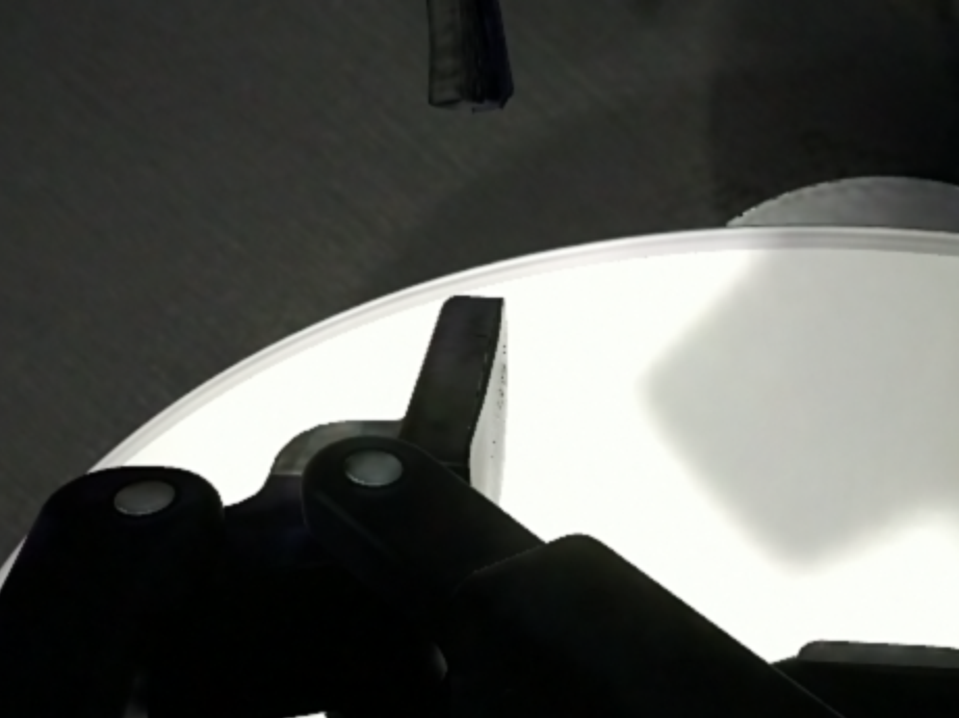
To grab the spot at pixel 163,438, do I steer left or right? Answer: Left
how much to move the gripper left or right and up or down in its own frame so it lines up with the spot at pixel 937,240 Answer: Right: 69 millimeters; down: 81 millimeters
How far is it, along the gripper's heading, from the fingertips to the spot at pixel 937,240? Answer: 243 millimeters
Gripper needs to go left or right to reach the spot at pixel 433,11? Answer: Left
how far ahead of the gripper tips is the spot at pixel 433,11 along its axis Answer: 345 millimeters
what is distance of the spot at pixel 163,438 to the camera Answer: 514 millimeters
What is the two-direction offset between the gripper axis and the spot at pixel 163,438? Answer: Left: 208 millimeters; down: 184 millimeters
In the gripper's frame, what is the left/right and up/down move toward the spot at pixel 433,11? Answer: Left: 104 millimeters; down: 33 millimeters
